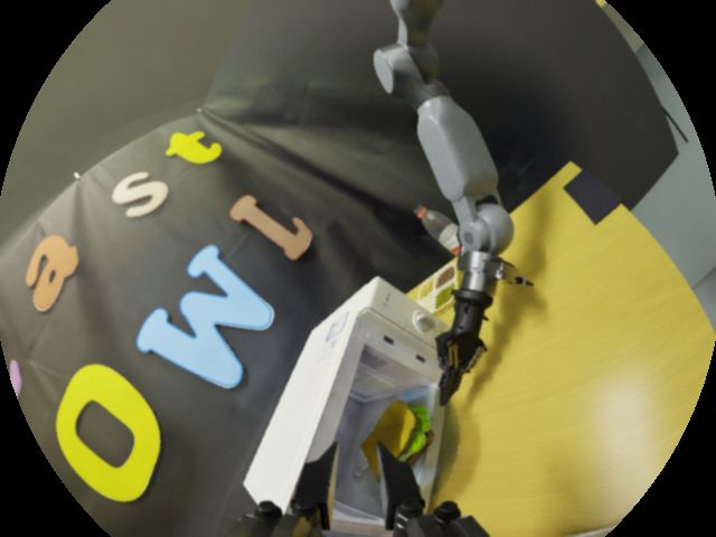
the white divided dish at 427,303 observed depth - 28.8 in
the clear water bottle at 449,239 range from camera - 23.9 in
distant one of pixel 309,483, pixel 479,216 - pixel 479,216
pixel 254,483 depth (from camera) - 11.9 in
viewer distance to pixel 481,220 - 14.4 in
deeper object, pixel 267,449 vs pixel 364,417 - pixel 364,417
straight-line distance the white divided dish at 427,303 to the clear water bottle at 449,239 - 8.6 in
